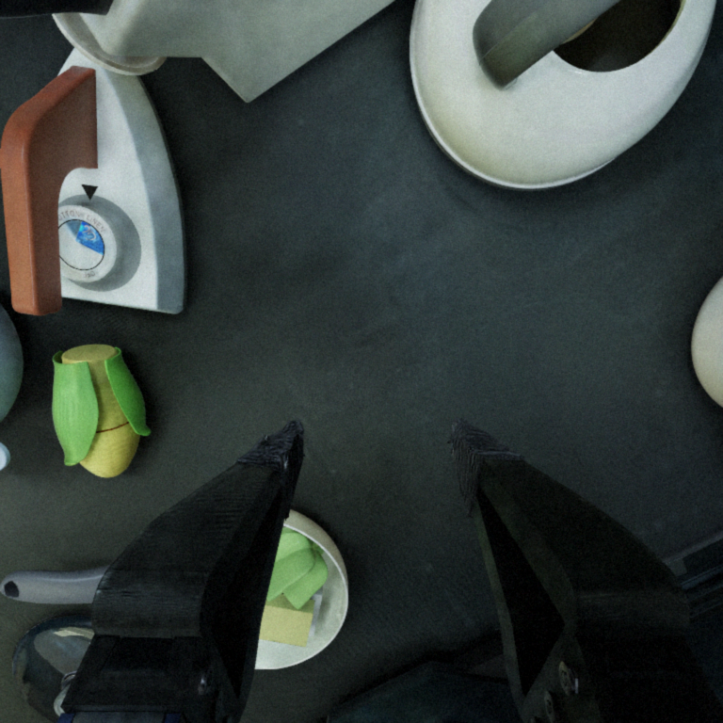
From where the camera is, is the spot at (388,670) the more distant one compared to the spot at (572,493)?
yes
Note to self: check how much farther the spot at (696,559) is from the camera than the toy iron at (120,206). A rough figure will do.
0.09 metres
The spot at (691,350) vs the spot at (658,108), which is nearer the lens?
the spot at (658,108)
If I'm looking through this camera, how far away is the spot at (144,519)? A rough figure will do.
0.30 metres
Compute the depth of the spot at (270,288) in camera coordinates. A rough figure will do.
0.25 metres
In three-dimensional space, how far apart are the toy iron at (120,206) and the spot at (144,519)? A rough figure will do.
0.20 metres
